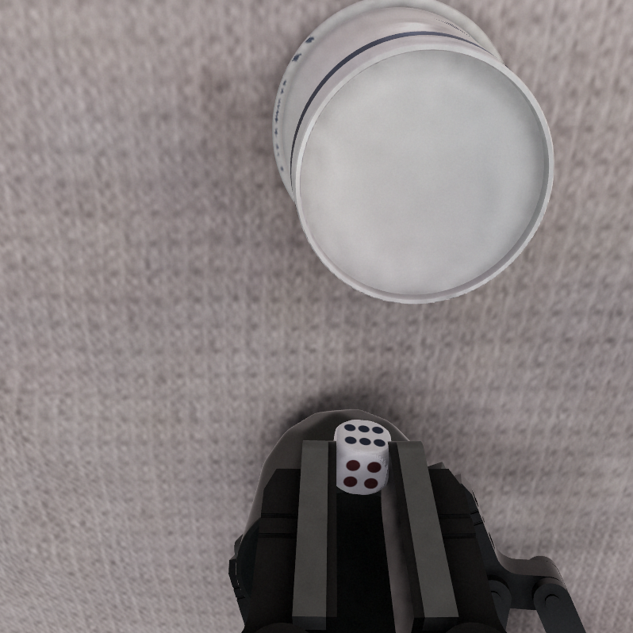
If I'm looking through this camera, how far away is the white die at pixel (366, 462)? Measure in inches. 4.3 in
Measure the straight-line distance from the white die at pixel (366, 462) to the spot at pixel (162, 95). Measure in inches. 5.7 in
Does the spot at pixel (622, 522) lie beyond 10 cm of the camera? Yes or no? yes
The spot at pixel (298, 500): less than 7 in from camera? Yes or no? yes
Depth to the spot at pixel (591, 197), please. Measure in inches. 8.0 in
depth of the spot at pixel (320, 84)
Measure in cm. 12.4 cm
